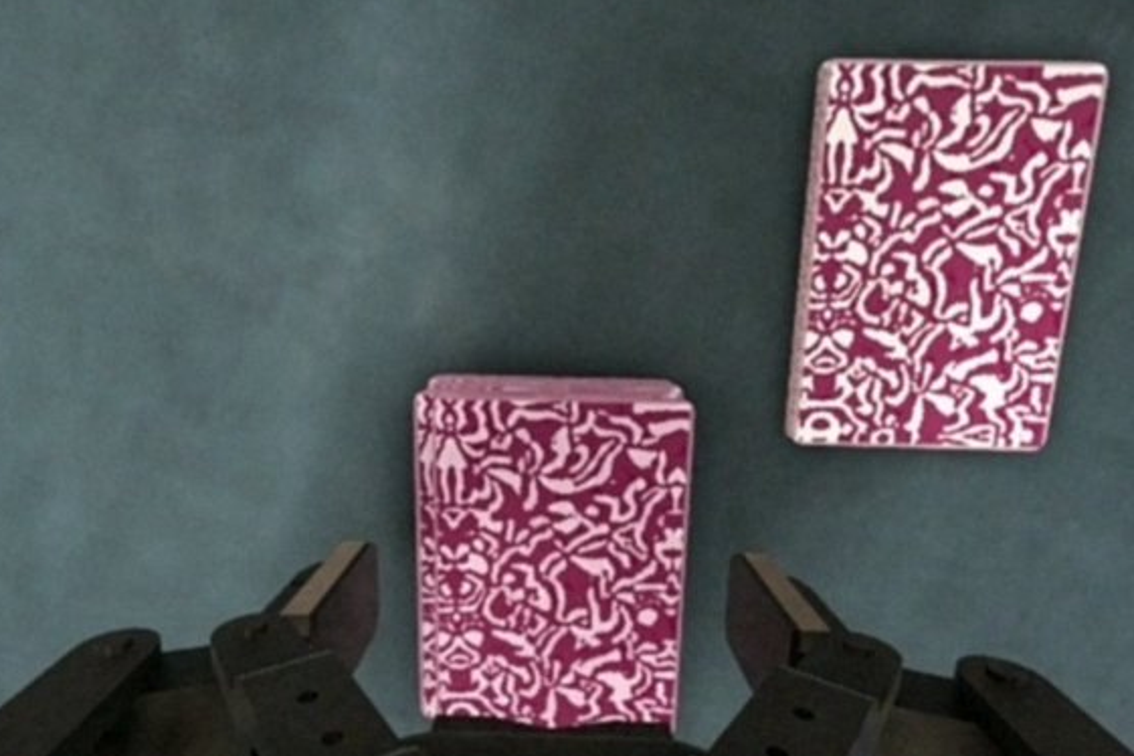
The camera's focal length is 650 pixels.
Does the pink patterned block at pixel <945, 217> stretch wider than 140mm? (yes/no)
No.
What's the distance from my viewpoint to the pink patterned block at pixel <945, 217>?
The depth is 153mm.
